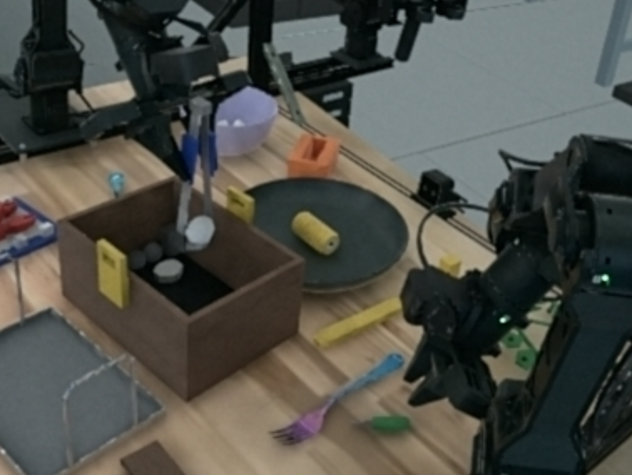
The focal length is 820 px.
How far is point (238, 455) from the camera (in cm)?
79.5
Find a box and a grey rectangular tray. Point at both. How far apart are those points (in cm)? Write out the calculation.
Box: at (116, 263), depth: about 83.4 cm
Grey rectangular tray: at (42, 429), depth: about 79.0 cm
Offset in the image plane: about 16.2 cm
Depth offset = 83.4 - 79.0 = 4.4 cm
Straight-line distance = sqrt(offset in the image plane^2 + depth offset^2) = sqrt(16.2^2 + 4.4^2) = 16.8 cm
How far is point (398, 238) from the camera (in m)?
1.13
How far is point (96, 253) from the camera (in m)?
0.88
